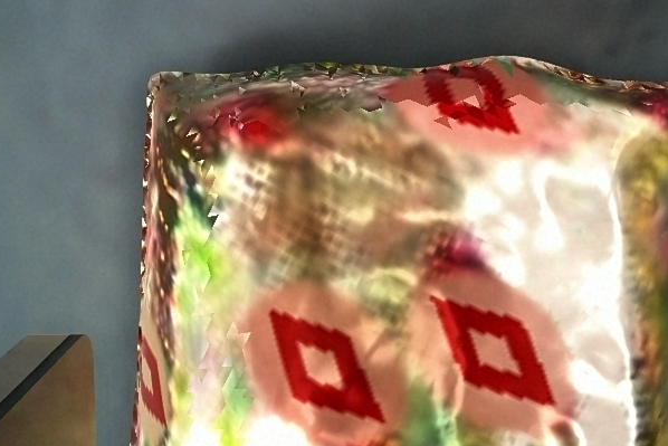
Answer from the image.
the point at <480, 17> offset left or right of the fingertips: right 1.1 cm
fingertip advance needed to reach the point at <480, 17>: 3.6 cm
